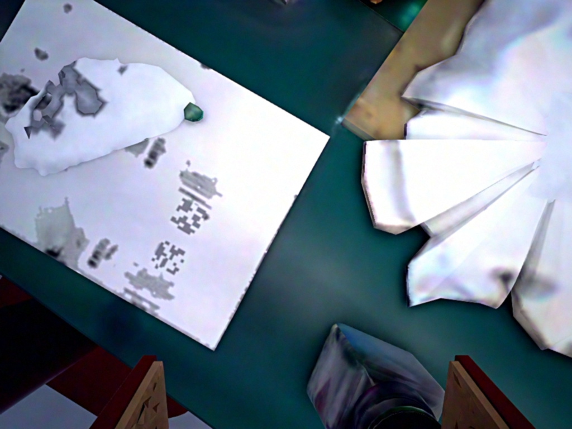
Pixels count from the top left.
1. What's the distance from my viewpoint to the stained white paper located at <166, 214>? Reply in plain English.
From the lens, the stained white paper located at <166, 214> is about 27.3 centimetres away.
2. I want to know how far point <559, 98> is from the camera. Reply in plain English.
The camera's distance to point <559, 98> comes out to 23.7 centimetres.
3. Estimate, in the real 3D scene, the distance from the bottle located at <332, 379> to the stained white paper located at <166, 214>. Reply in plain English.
Measured point to point, the bottle located at <332, 379> and the stained white paper located at <166, 214> are 17.4 centimetres apart.
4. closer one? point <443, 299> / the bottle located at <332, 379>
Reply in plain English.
Of point <443, 299> and the bottle located at <332, 379>, the lower depth value goes to the bottle located at <332, 379>.
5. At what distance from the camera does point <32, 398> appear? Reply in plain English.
Along the camera's viewing axis, point <32, 398> is 105.9 centimetres out.
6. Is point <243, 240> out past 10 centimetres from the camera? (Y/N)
Y
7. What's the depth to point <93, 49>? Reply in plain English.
The range from the camera to point <93, 49> is 27.5 centimetres.
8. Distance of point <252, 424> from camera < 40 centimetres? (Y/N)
Y
